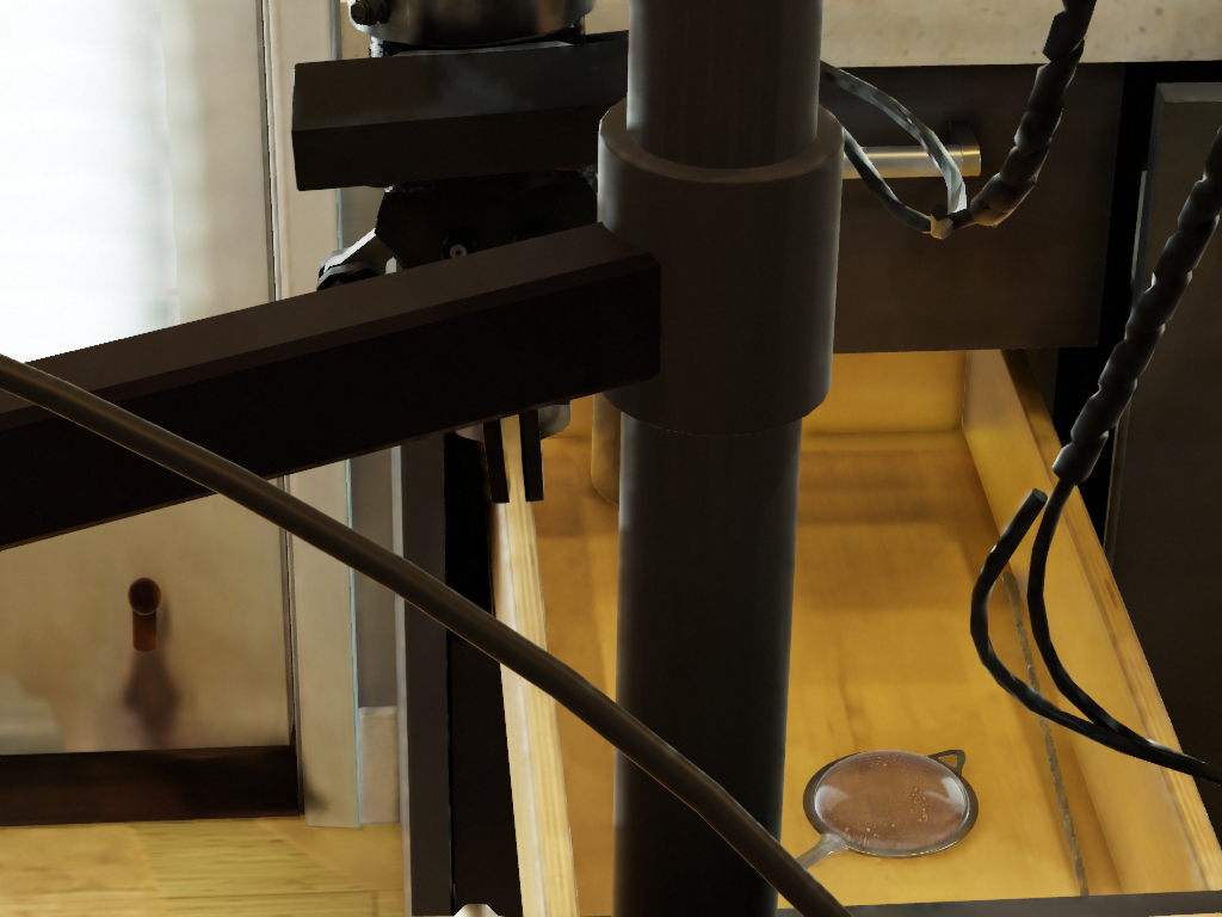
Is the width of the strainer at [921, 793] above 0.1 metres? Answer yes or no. no
